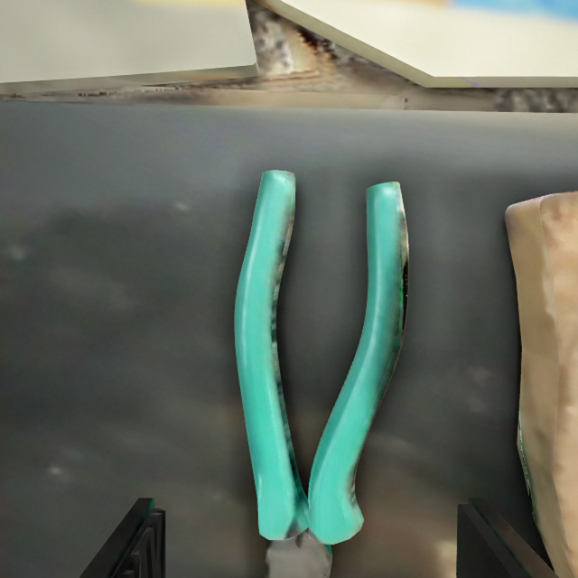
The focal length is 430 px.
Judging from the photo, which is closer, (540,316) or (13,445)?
(540,316)

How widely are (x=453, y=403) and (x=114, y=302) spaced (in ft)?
0.41

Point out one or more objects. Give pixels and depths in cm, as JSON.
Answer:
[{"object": "green handled pliers", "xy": [284, 496], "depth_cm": 13.7}]

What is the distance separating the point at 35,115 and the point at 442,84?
143mm

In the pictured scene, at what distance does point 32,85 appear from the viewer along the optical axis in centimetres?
15.3

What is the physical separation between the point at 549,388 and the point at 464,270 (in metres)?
0.04

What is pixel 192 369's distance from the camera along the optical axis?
0.15 metres

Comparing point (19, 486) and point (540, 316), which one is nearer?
point (540, 316)

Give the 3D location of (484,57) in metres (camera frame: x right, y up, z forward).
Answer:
(0.067, 0.079, 0.147)

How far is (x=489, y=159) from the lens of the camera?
0.15 meters

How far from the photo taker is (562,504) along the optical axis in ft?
0.41

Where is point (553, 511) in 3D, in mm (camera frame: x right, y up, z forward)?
(79, -67, 129)

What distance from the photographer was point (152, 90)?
15.9 cm

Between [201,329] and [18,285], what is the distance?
0.216 ft

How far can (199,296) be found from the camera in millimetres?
150

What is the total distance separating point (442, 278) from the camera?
0.489ft

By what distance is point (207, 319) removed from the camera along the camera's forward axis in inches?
5.93
